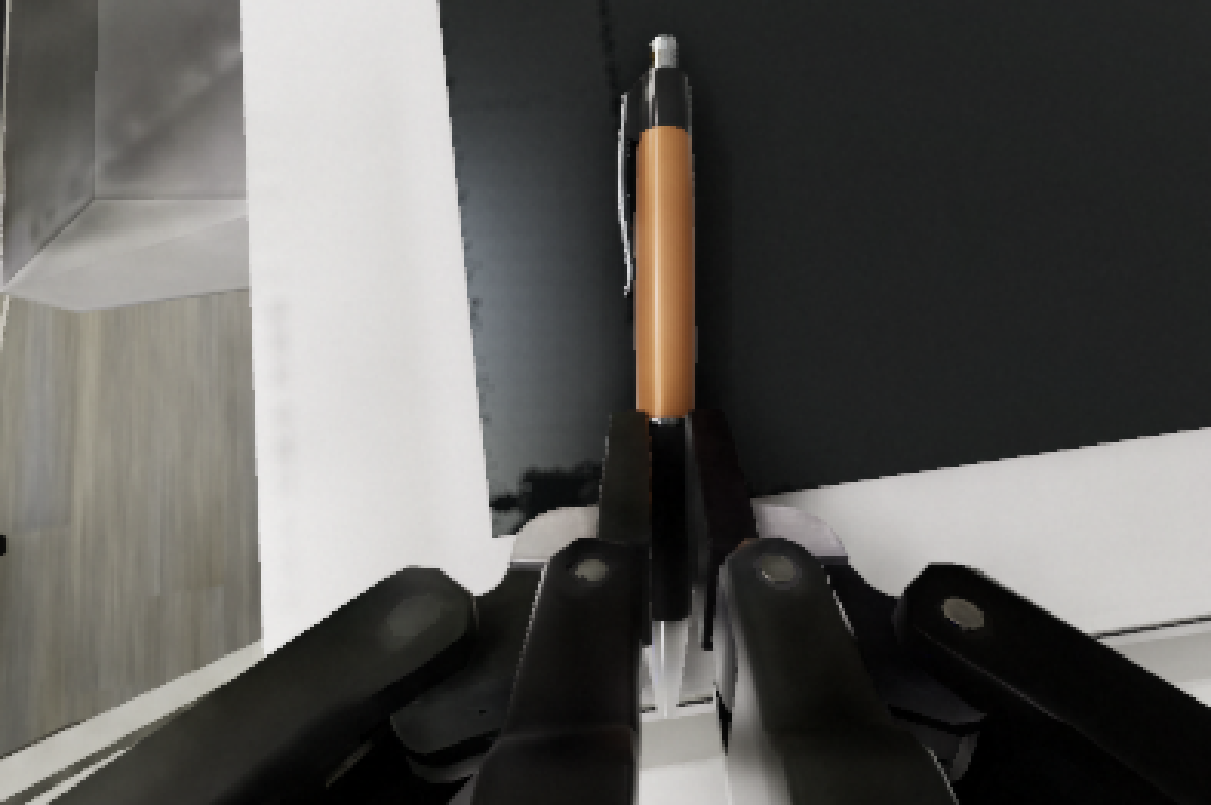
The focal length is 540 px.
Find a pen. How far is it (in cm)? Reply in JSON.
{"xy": [653, 139], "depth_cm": 11.3}
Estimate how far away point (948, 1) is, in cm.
13.9
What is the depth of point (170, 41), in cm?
17.0
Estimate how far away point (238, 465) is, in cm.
111.3
